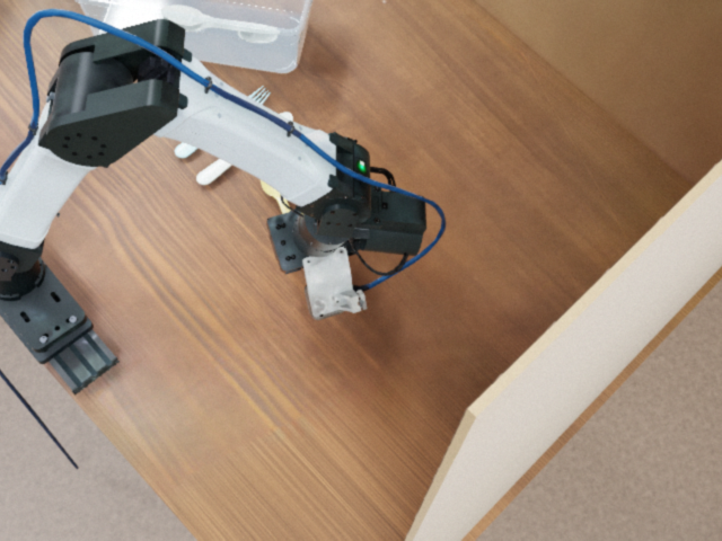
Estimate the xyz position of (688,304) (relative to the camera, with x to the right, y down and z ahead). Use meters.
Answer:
(0.416, 0.044, 1.161)

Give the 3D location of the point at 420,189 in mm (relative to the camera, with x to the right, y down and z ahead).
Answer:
(79, -107, 1220)

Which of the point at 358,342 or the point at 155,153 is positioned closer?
the point at 358,342

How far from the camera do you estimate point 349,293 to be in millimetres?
1047

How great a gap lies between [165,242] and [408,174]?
33.3cm

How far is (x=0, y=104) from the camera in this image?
1.25 metres

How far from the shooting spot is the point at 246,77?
4.234ft

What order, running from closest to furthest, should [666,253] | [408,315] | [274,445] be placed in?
[666,253], [274,445], [408,315]

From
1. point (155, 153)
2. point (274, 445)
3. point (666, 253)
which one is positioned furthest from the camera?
point (155, 153)

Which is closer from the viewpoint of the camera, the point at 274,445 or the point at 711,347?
the point at 274,445

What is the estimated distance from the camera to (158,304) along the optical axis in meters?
1.12

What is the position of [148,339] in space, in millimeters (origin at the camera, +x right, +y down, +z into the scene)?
(-255, 83, 1102)

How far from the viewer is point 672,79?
45.60 inches

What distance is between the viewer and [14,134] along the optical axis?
4.024 ft

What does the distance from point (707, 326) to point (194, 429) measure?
1.32 metres

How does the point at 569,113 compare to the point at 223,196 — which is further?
the point at 569,113

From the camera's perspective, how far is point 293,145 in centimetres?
83.5

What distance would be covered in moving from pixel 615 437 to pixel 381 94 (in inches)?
37.17

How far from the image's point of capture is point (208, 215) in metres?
1.19

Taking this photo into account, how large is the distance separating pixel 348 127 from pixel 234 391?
40.6 centimetres

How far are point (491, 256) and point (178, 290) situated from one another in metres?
0.40

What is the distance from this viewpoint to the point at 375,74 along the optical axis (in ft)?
4.28

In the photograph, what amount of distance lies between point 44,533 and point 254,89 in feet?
3.15
